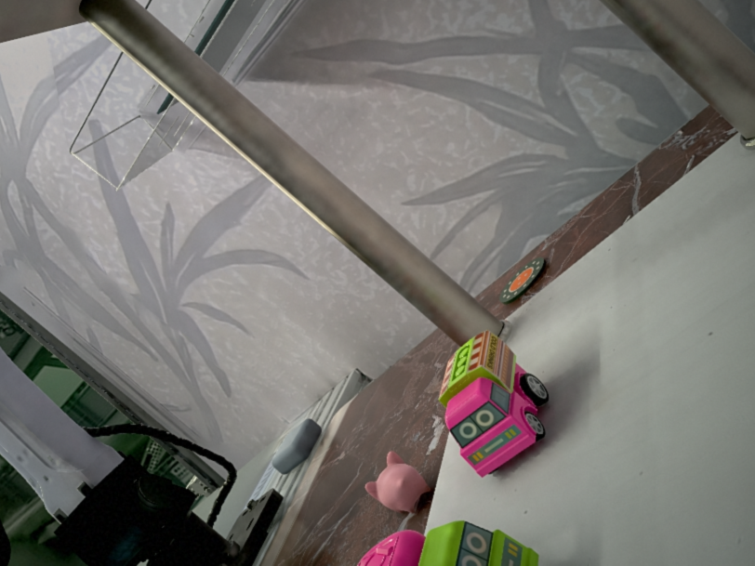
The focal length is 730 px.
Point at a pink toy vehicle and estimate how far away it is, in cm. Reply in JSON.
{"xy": [475, 397], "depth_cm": 26.3}
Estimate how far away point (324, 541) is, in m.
0.575
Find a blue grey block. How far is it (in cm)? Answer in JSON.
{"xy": [290, 459], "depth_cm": 79.8}
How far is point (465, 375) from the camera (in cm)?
27.3
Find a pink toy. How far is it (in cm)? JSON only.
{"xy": [391, 490], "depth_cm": 47.4}
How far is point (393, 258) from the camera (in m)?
0.362
